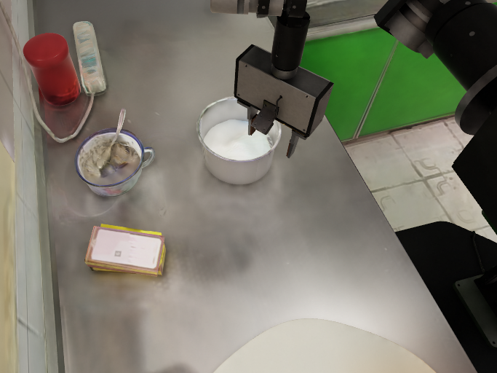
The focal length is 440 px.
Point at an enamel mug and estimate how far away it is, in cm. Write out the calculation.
Pixel: (130, 156)
Opposite edges: (90, 188), (131, 132)
Apparent size = √((131 − 90)² + (188 − 132)²) = 69 px
True size ≈ 13.3 cm
Distance = focal length × true size ÷ apparent size = 440 × 13.3 ÷ 69 = 84.8 cm
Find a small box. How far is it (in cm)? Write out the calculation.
Pixel: (139, 245)
Opposite edges: (88, 244), (161, 255)
Apparent size = √((161 − 88)² + (255 − 244)²) = 74 px
True size ≈ 12.0 cm
Distance = focal length × true size ÷ apparent size = 440 × 12.0 ÷ 74 = 71.4 cm
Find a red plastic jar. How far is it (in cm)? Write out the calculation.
Pixel: (60, 80)
Opposite edges: (39, 34), (67, 104)
Apparent size = √((67 − 39)² + (104 − 34)²) = 75 px
True size ≈ 15.8 cm
Distance = focal length × true size ÷ apparent size = 440 × 15.8 ÷ 75 = 92.7 cm
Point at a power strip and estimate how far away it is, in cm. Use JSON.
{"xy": [84, 54], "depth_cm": 103.7}
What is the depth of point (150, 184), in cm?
85.9
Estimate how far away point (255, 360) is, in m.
0.664
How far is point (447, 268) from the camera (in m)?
1.209
